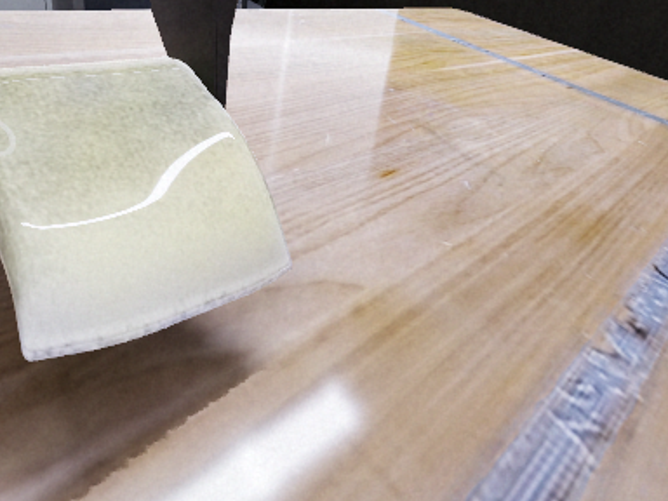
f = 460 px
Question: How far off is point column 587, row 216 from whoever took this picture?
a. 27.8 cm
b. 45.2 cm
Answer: a. 27.8 cm

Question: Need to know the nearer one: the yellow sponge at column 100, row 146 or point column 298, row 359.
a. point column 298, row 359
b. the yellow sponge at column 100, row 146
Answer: b. the yellow sponge at column 100, row 146

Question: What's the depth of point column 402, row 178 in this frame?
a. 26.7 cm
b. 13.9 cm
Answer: a. 26.7 cm

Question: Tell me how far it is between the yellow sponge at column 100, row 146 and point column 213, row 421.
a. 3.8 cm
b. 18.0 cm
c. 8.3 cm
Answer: c. 8.3 cm

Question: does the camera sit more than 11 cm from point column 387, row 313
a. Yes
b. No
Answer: a. Yes

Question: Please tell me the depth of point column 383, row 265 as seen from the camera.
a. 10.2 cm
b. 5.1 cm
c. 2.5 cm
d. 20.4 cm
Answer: d. 20.4 cm

